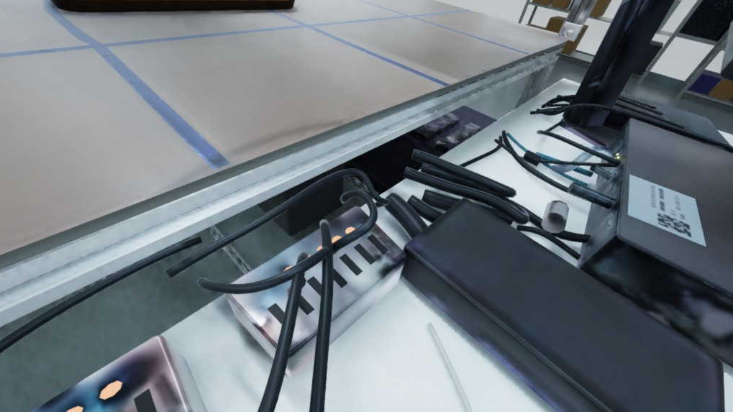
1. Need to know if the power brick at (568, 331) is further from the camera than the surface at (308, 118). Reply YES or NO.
NO.
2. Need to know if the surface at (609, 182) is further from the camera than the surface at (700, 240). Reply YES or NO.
YES.
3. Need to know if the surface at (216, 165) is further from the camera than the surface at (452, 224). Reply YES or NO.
NO.
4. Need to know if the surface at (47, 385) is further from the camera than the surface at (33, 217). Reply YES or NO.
YES.
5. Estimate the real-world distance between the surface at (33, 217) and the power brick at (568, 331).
27.8 cm.
